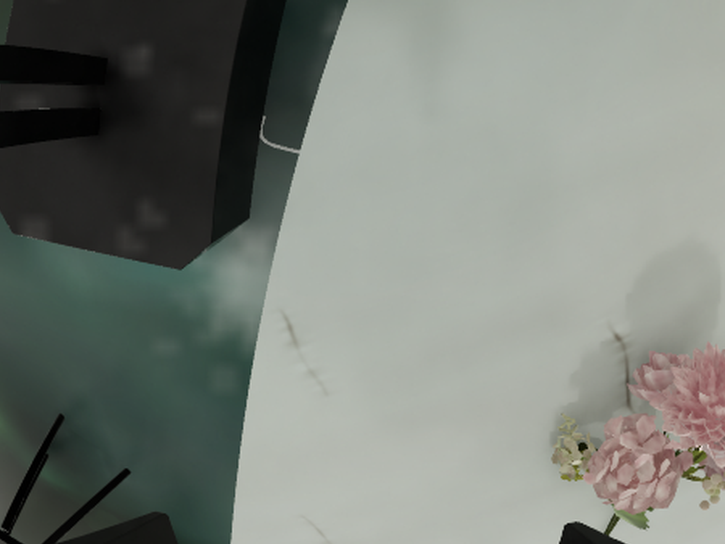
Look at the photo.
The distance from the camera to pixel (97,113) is 0.611 metres.
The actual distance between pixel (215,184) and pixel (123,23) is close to 0.364 metres.
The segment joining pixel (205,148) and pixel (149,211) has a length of 0.162 metres.
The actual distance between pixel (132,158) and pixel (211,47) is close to 0.240 metres.
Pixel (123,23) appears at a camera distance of 0.564 metres.
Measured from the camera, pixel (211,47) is 0.578 metres away.
